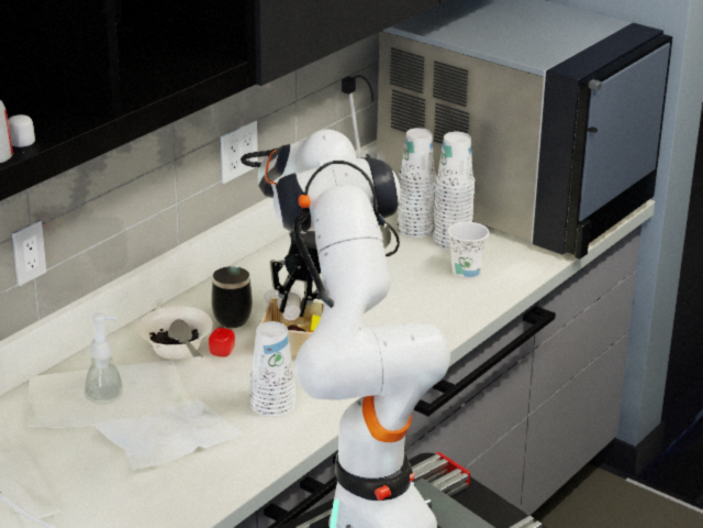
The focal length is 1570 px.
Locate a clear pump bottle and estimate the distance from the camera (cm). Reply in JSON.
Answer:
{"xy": [102, 376], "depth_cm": 301.2}

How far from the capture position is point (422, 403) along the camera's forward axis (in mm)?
3196

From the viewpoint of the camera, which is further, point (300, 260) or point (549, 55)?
point (549, 55)

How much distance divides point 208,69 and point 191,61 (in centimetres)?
5.3

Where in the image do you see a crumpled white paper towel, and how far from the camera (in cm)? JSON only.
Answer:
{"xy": [156, 439], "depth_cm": 293.7}

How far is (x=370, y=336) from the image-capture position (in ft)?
8.277

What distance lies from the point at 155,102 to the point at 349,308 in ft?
1.650

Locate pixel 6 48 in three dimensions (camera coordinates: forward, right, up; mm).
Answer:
(2720, -598, 372)

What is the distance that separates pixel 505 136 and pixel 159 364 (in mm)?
959

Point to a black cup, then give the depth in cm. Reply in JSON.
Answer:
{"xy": [233, 288], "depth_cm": 323.7}

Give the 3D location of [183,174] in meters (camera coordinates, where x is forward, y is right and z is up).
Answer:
(3.334, -0.356, 0.190)

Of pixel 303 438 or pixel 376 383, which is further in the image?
pixel 303 438

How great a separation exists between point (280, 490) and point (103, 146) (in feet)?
2.350

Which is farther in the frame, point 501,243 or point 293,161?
point 501,243

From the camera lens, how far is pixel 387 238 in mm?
2683

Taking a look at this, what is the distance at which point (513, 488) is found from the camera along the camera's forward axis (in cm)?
375.7

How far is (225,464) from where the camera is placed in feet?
9.438

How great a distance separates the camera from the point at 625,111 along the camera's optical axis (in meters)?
3.520

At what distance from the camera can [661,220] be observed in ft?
12.635

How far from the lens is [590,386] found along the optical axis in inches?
155.15
